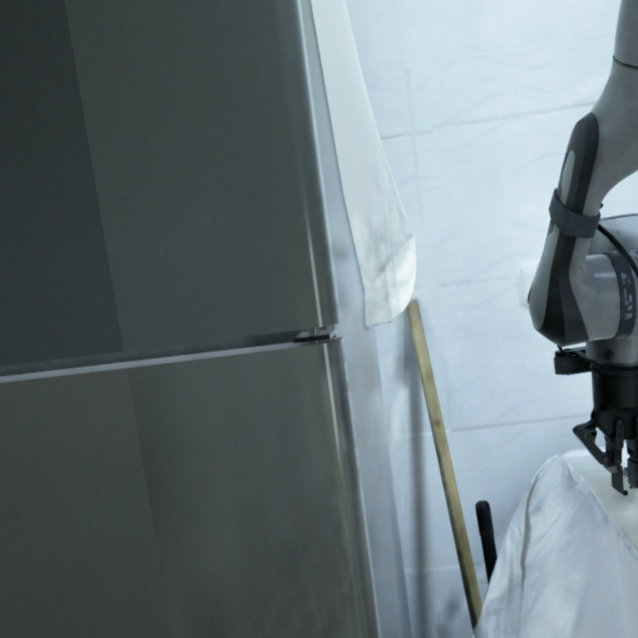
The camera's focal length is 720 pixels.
Prompt: Depth-wise, the wooden stick at (x=431, y=398) or pixel (x=20, y=629): which comes first?
[A] the wooden stick at (x=431, y=398)
[B] pixel (x=20, y=629)
Response: B

Prompt: Can you tell if pixel (x=349, y=340) is closer to the camera than the black rod at (x=490, y=556)?
[A] No
[B] Yes
Response: B

Prompt: In the actual world, the wooden stick at (x=431, y=398) is how far from the black rod at (x=490, y=556)?
[A] 50.3 cm
[B] 169.7 cm
[C] 92.4 cm
[D] 27.4 cm
Response: D

Prompt: Identify whichever of pixel (x=141, y=174) and pixel (x=596, y=234) lies farther from the camera.
[A] pixel (x=141, y=174)
[B] pixel (x=596, y=234)
Response: B

Prompt: In this picture, how far from the camera is pixel (x=221, y=153)?
[A] 152.3 cm
[B] 59.2 cm
[C] 94.9 cm
Response: B

Prompt: So how far away from us is pixel (x=273, y=624) in this picture?
[A] 89.4 cm
[B] 61.9 cm
Response: B

Prompt: What distance separates pixel (x=189, y=153) from the camera?
[A] 59.3 cm
[B] 14.5 cm
[C] 29.3 cm
Response: A

